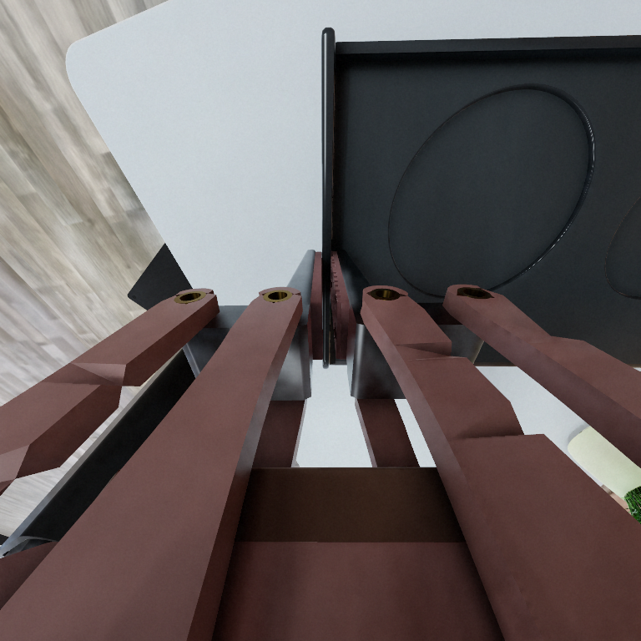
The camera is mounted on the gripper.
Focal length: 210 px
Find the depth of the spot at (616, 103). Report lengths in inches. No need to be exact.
Close to 3 inches.
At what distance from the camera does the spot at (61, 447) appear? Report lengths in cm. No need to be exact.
2 centimetres or so.
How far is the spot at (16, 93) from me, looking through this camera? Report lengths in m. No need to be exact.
Around 0.69 metres.
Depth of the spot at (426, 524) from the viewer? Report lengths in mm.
Depth: 17 millimetres.
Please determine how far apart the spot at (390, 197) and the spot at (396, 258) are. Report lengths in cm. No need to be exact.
Roughly 3 centimetres in a straight line.
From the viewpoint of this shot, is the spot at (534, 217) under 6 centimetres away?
no
